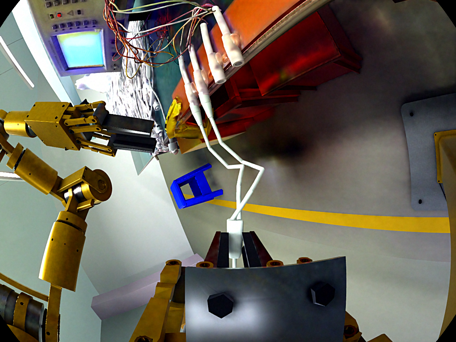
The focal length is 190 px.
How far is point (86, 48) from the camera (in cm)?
24.4
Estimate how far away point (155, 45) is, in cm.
34.4
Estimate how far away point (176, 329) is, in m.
0.067
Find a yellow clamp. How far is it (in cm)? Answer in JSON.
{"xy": [171, 118], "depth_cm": 30.8}
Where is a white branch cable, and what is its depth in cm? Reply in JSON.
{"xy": [248, 195], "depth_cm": 18.5}
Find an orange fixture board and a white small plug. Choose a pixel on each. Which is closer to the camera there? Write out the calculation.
Orange fixture board: pixel (231, 45), depth ≈ 14.3 cm
White small plug: pixel (204, 101), depth ≈ 21.1 cm
Comparison: 14.3 < 21.1
Closer to the camera: orange fixture board
